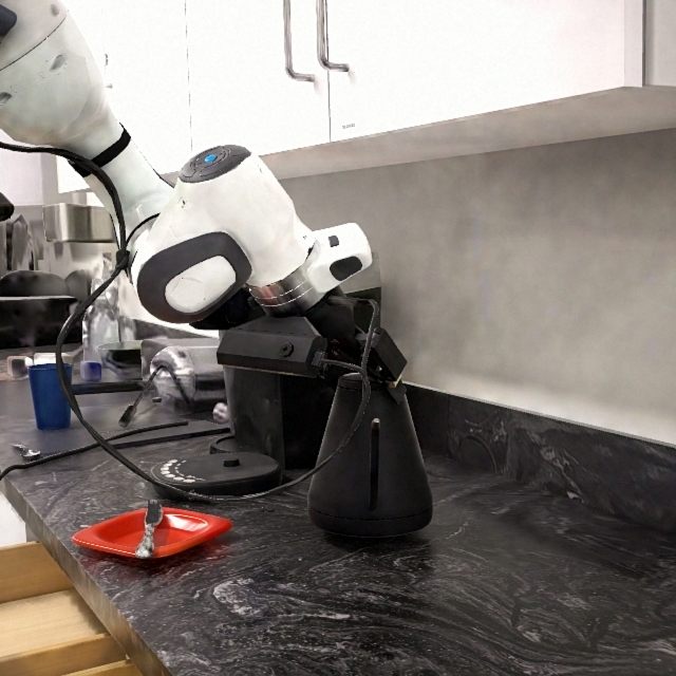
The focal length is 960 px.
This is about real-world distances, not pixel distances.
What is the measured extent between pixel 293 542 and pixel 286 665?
312mm

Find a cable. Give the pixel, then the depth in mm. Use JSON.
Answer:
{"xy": [5, 471], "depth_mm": 1433}

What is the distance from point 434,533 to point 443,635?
0.278 m

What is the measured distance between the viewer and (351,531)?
105.7 cm

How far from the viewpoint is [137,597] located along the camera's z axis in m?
0.951

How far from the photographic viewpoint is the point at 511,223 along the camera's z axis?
1.320 metres

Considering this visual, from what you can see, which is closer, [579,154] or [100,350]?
[579,154]

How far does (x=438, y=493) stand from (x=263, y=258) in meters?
0.492

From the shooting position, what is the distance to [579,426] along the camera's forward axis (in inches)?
47.79

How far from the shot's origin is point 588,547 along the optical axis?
3.461ft

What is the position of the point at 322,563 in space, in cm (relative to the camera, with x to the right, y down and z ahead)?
(-1.6, 24.2, 103.0)

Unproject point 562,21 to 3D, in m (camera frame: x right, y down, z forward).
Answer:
(0.175, -0.247, 0.751)

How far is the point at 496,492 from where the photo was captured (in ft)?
4.194

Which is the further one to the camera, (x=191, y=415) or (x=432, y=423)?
(x=191, y=415)

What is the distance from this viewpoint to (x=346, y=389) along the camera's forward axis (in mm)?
1085

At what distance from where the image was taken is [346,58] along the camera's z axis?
41.23 inches

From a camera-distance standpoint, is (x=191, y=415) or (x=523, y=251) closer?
(x=523, y=251)

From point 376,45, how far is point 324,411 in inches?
24.13
